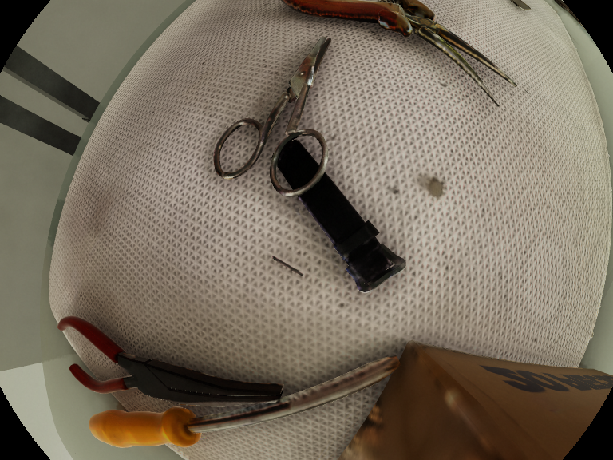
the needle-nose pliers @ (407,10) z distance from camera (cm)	8.7
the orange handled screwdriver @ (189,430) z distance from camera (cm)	6.8
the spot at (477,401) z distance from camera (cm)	3.0
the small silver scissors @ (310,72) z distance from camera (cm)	8.9
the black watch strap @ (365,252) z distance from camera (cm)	7.6
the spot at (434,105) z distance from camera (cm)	8.5
